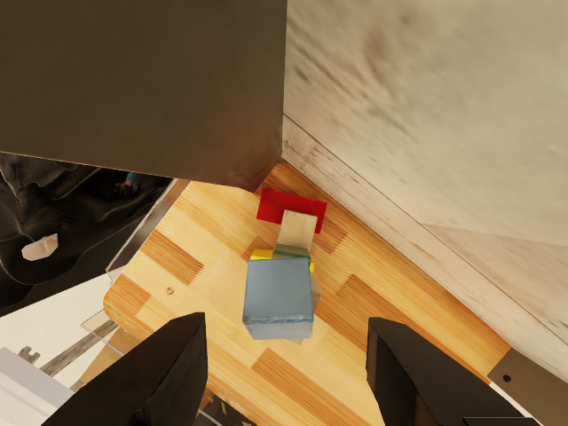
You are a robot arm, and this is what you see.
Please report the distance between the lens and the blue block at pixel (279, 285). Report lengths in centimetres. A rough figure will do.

10

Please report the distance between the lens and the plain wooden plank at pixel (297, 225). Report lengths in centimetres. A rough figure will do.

19

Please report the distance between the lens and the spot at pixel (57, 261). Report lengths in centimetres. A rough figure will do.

33

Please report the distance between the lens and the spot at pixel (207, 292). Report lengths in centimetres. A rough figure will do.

24

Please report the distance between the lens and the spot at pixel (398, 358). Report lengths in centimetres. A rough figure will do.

6

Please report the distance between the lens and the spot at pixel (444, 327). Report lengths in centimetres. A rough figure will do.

25

